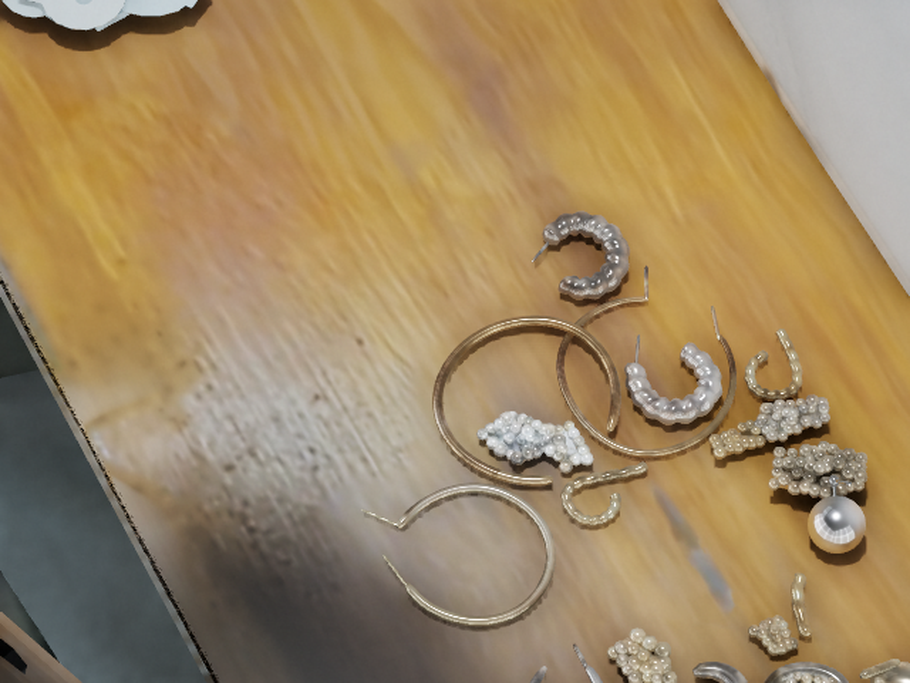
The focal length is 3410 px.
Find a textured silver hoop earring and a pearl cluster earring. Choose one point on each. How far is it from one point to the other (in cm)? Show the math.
Textured silver hoop earring: at (614, 276), depth ≈ 104.7 cm
Pearl cluster earring: at (622, 652), depth ≈ 98.0 cm
Offset in the image plane ≈ 10.9 cm
Depth offset = 104.7 - 98.0 = 6.7 cm
Straight-line distance = sqrt(offset in the image plane^2 + depth offset^2) = sqrt(10.9^2 + 6.7^2) = 12.8 cm
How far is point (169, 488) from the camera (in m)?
1.011
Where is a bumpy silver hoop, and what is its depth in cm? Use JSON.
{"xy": [711, 386], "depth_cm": 102.6}
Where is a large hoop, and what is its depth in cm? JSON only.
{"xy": [447, 615], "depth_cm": 98.7}
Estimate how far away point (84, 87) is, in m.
1.087
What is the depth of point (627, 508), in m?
1.012
